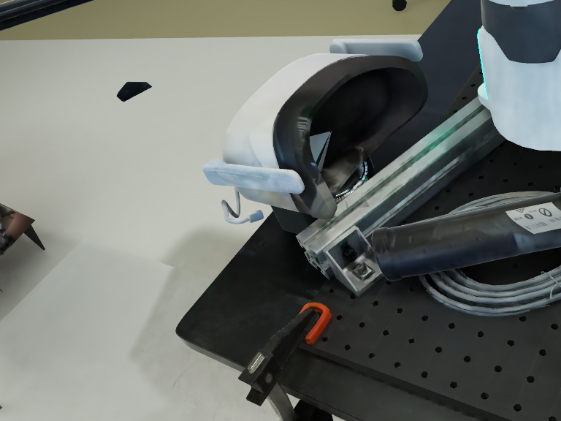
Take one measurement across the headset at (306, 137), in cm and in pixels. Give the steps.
Actual size: about 25.0 cm
Opposite edges: (236, 224), (388, 38)
Size in pixels = sqrt((388 - 236)^2 + (224 - 38)^2) = 240 px
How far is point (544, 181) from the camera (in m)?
0.65
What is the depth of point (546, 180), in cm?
64.7
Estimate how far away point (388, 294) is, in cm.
61.6
